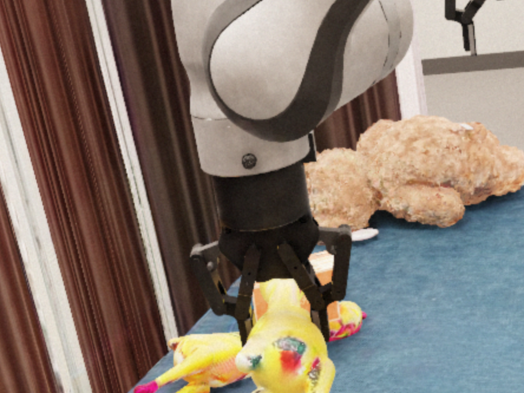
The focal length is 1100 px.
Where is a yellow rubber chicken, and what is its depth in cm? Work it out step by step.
Position in the image: (272, 348)
Edges: (251, 375), (326, 357)
Apparent size = √((326 − 251)² + (375 − 357)²) = 77 px
Actual size ≈ 6.3 cm
Distance = focal length × actual size / apparent size = 1100 × 6.3 / 77 = 90.0 cm
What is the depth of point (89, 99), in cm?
175.2
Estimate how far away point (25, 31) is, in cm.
144.6
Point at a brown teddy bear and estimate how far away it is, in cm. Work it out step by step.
Position in the image: (379, 172)
Edges: (408, 119), (425, 222)
Apparent size = √((425 − 408)² + (222 − 119)²) = 104 px
Actual size ≈ 16.0 cm
Distance = focal length × actual size / apparent size = 1100 × 16.0 / 104 = 169.2 cm
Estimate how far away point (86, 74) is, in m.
1.747
